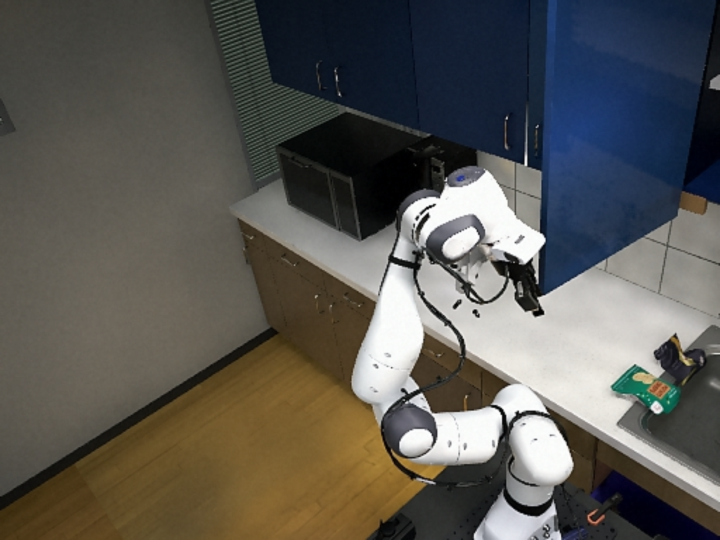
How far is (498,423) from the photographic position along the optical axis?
142.0 centimetres

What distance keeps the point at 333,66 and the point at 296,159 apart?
0.495 meters

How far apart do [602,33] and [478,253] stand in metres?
0.451

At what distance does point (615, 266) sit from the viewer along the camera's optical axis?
232.6 cm

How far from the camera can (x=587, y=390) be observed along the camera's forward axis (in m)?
1.948

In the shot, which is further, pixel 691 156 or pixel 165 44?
pixel 165 44

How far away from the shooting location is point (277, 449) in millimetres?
3012

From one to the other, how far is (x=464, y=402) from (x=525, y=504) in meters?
0.782

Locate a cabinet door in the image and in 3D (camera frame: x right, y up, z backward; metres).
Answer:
(265, 255), at (-0.455, 0.071, -3.147)

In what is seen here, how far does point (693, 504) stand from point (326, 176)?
1.683 metres

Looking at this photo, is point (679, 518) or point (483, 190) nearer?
point (483, 190)

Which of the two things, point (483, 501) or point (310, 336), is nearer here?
point (483, 501)

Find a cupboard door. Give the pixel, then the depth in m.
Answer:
(290,24), 2.473 m

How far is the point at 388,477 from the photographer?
110.70 inches

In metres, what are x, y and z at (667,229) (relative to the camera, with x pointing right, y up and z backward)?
(0.978, 0.128, -2.092)

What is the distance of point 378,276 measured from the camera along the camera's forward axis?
2531mm

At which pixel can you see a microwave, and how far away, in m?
[345,186], 2.574 m

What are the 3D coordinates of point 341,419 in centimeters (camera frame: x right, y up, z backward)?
(-9.0, -70.7, -310.3)

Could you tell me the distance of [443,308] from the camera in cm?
232.9

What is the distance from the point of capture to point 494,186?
3.755 feet
